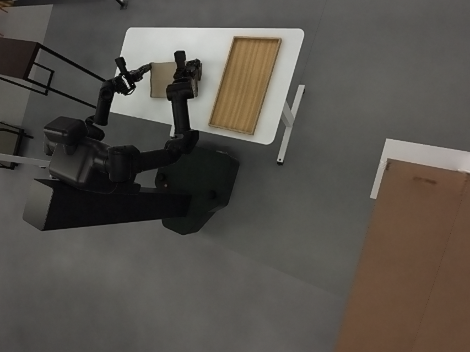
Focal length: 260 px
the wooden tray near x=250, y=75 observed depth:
4.6 feet
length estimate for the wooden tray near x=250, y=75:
1.6 feet
